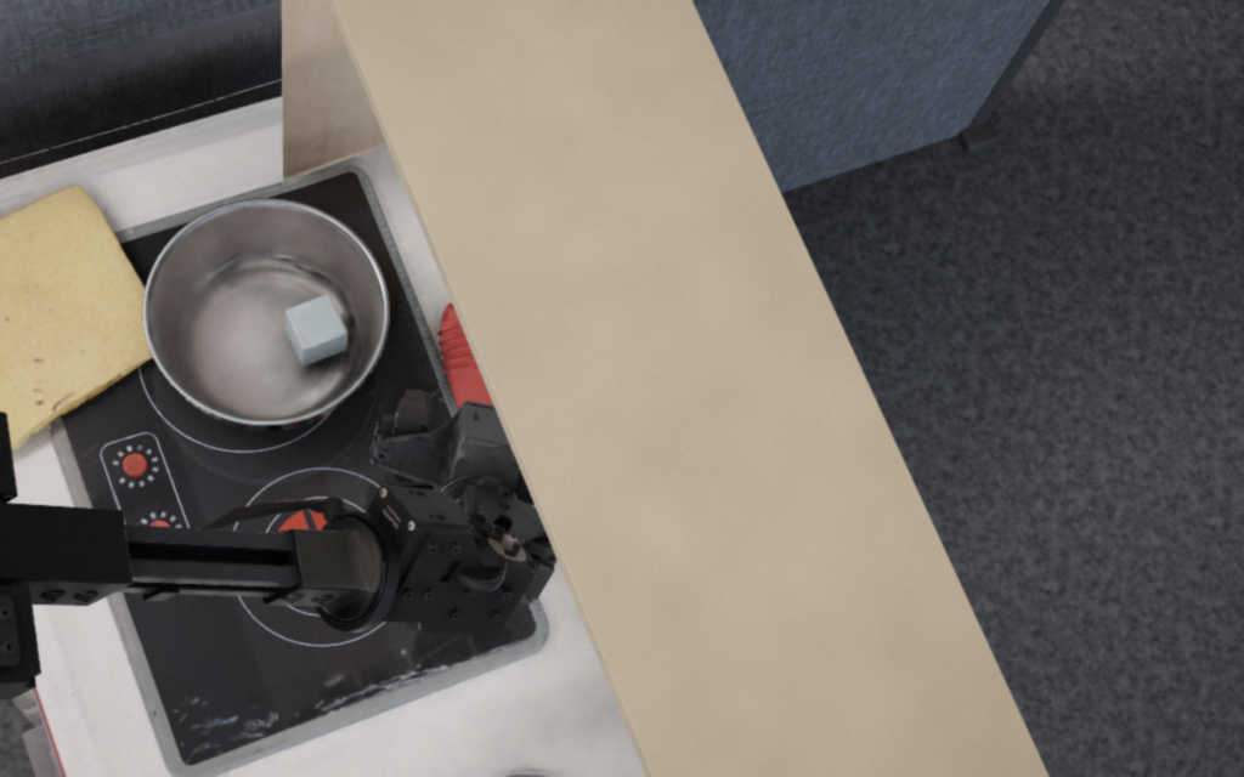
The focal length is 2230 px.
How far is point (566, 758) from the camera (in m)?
1.09
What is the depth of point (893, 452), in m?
0.70
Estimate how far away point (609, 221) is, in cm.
71.1
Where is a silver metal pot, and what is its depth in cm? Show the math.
Position in the image: (190, 299)
Edges: (182, 396), (350, 228)
Size in the image = √((350 - 182)² + (396 - 228)²) = 238 px
True size ≈ 11.9 cm
Depth = focal length × true size / size in the image = 2230 × 11.9 / 238 = 111.5 cm
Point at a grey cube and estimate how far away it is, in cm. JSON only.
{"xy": [311, 330], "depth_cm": 110.9}
